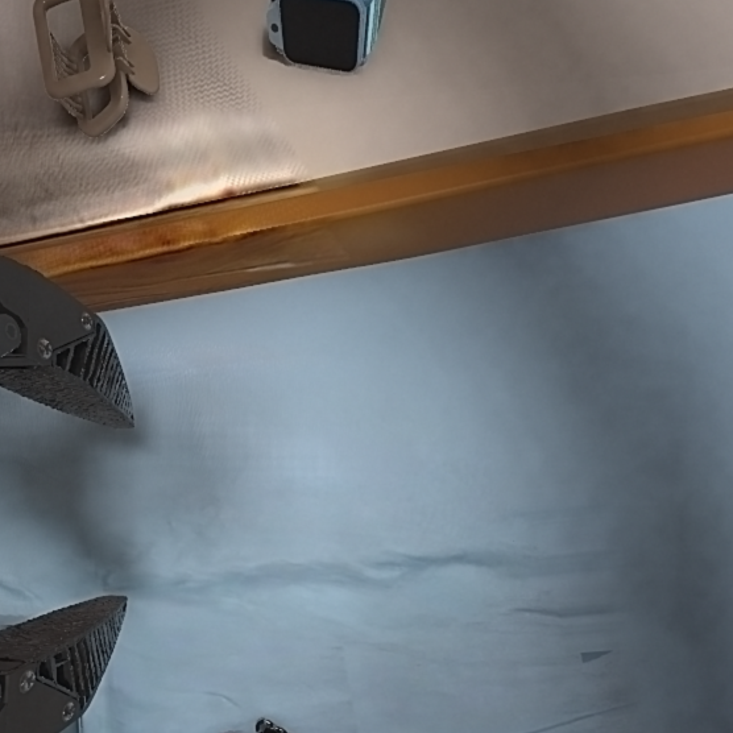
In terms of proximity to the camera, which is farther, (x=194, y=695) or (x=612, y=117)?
(x=612, y=117)

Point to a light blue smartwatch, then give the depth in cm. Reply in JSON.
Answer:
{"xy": [332, 0], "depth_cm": 26.0}

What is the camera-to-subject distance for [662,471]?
303 millimetres

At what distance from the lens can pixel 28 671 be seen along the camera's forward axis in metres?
0.079

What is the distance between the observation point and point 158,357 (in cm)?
26.7

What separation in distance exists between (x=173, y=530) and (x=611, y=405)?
0.949 feet

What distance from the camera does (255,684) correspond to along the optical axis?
0.238 metres

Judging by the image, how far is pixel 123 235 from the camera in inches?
10.78

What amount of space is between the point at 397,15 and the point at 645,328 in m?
0.234

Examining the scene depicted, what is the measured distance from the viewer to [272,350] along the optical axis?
27.6 centimetres

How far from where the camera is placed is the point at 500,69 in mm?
297

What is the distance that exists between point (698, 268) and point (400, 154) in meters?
0.213

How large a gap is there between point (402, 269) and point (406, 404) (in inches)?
4.21

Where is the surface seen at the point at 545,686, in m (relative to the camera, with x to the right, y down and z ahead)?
(0.110, 0.202, 0.252)

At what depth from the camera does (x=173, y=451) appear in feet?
0.811

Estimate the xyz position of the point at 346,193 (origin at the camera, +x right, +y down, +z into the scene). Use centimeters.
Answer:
(-2.0, -9.2, 29.1)

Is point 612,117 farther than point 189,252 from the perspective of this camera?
Yes
